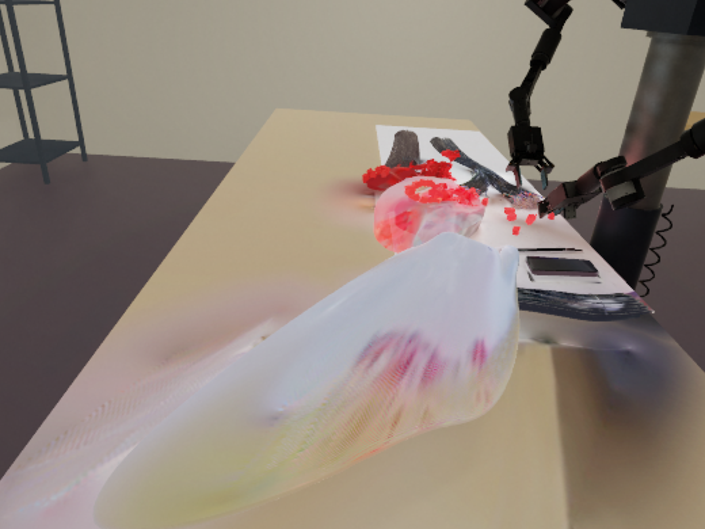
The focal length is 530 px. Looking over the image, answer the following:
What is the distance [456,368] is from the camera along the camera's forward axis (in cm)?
83.1

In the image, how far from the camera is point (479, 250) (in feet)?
3.871

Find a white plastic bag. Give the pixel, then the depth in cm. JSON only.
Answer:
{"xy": [426, 337], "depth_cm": 88.6}

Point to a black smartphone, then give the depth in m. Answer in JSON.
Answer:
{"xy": [580, 269], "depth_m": 1.272}

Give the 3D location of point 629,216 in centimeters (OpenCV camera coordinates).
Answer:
(75.5, -13.1, 142.2)

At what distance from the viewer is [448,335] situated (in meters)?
0.899

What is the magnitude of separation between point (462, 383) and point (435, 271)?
1.051 feet

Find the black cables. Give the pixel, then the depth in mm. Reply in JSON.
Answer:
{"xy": [612, 308], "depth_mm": 1083}

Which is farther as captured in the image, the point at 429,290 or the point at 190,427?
the point at 429,290

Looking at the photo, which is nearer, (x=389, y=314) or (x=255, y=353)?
(x=255, y=353)

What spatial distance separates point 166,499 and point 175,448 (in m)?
0.071

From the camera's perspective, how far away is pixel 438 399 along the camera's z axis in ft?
2.499

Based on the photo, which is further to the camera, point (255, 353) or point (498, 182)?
point (498, 182)

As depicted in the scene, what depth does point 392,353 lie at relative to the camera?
83.6 centimetres

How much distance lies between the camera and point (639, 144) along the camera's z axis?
4.464ft

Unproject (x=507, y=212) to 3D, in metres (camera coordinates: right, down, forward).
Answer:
(0.479, -0.160, 1.617)

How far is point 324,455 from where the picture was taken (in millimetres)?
644

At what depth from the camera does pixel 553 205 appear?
52.63 inches

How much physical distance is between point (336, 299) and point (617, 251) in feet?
3.057

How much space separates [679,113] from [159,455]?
1382 mm
